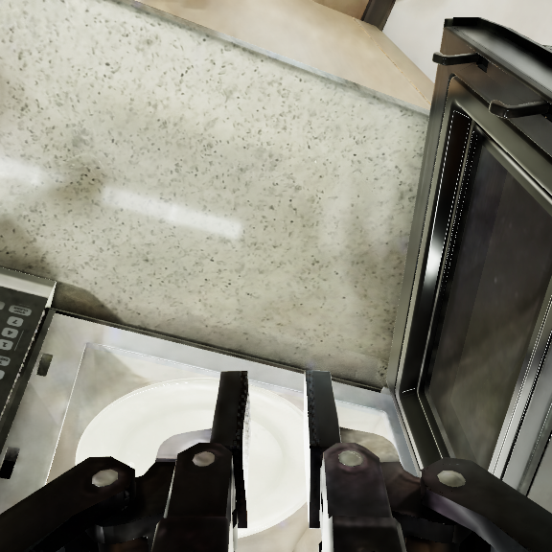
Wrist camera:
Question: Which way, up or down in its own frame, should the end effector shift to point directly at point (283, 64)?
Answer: It's up.

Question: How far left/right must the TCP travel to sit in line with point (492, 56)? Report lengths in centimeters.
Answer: Approximately 14.0cm right.

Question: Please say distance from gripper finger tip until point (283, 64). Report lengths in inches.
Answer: It's 15.0in.

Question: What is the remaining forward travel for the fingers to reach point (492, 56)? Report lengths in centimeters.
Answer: Approx. 26.4cm.

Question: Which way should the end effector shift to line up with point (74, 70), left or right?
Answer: Should be left.

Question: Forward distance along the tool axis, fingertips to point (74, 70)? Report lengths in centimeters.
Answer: 35.7cm or so.

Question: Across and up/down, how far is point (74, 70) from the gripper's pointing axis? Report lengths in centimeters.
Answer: Move 15.8cm left and 9.1cm up.

